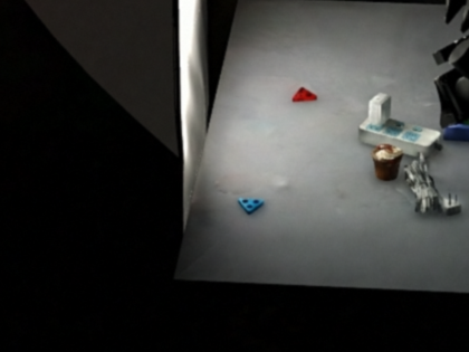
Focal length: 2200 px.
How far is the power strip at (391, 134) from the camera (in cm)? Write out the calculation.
True size ≈ 18.7 cm
Edges: (359, 125), (443, 148)
Apparent size = sqrt((443 - 359)^2 + (148 - 125)^2) = 87 px
Distance = focal length * true size / apparent size = 2200 * 18.7 / 87 = 472.9 cm
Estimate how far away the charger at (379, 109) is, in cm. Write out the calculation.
True size ≈ 7.2 cm
Edges: (379, 92), (379, 125)
Apparent size = 125 - 92 = 33 px
Distance = focal length * true size / apparent size = 2200 * 7.2 / 33 = 480.0 cm
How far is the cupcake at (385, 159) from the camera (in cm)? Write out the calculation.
True size ≈ 7.6 cm
Edges: (380, 179), (389, 144)
Apparent size = sqrt((389 - 380)^2 + (179 - 144)^2) = 36 px
Distance = focal length * true size / apparent size = 2200 * 7.6 / 36 = 464.4 cm
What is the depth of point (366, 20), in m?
5.122
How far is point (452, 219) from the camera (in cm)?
443.0
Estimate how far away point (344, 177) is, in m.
4.551
